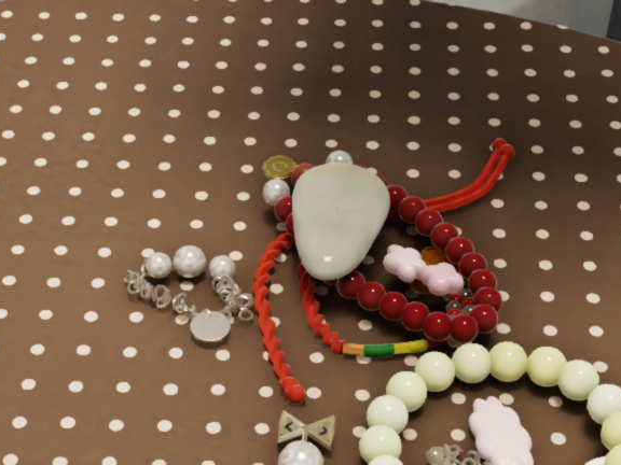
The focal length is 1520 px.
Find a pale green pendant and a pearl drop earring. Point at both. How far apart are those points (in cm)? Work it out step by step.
Pale green pendant: at (344, 214), depth ≈ 40.8 cm
Pearl drop earring: at (307, 452), depth ≈ 36.2 cm
Difference across the image ≈ 5.8 cm
Depth difference = 40.8 - 36.2 = 4.6 cm
Straight-line distance = √(difference across the image² + depth difference²) = √(5.8² + 4.6²) = 7.4 cm
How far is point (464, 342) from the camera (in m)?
0.393
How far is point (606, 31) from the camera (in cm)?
75.7
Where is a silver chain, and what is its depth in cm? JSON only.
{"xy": [217, 321], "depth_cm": 40.4}
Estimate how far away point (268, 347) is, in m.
0.396
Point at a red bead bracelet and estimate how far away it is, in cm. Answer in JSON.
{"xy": [457, 254], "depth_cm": 41.1}
